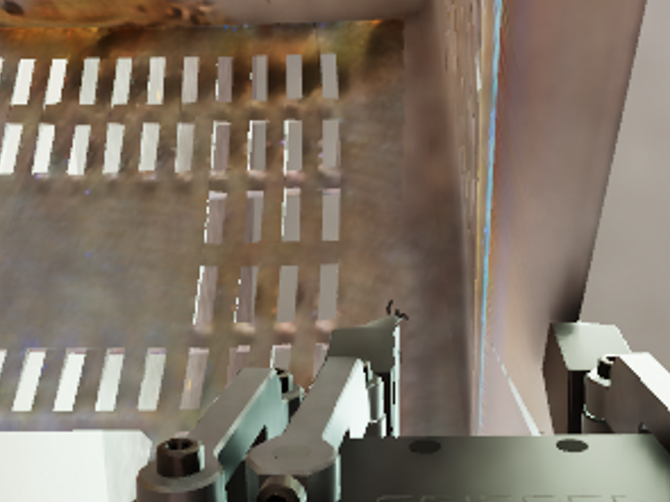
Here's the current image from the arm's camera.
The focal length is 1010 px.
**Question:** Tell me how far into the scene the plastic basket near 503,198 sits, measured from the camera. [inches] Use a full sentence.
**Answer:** Judging by eye, the plastic basket near 503,198 is 6.5 in from the camera.

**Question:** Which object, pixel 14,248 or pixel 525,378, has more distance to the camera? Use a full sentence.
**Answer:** Comparing pixel 14,248 with pixel 525,378, the object at greater depth is pixel 14,248.

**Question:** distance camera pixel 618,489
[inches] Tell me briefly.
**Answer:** The range from the camera to pixel 618,489 is 4.9 in.

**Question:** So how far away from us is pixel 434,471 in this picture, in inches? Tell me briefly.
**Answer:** Pixel 434,471 appears at a camera distance of 5.2 in.

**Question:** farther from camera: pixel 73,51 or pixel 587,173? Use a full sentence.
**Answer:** Between pixel 587,173 and pixel 73,51, the one that lies farther from the camera is pixel 73,51.

